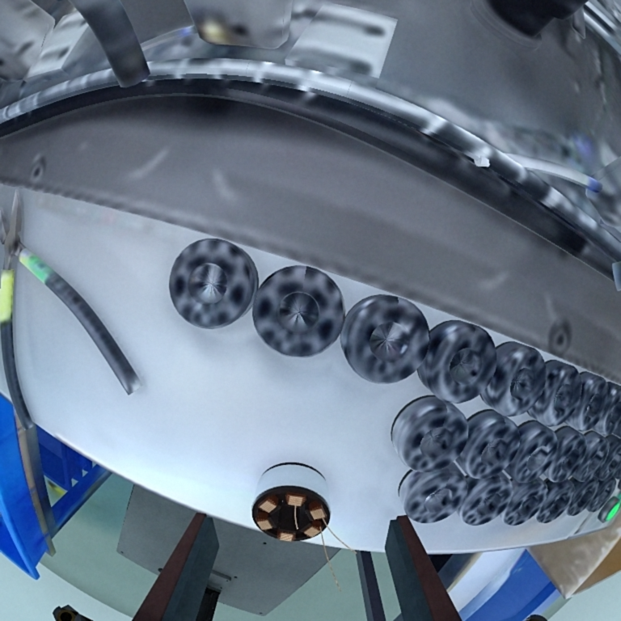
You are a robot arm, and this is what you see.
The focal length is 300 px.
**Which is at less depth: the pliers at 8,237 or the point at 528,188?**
point at 528,188

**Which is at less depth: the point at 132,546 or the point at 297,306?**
point at 297,306

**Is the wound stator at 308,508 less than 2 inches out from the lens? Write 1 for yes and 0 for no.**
0

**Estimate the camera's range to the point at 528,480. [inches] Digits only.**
4.8

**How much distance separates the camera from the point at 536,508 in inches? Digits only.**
4.9

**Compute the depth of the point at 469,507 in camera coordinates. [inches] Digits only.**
4.8

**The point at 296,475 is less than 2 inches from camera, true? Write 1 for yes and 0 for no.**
0

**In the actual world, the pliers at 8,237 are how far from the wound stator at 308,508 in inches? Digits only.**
8.8

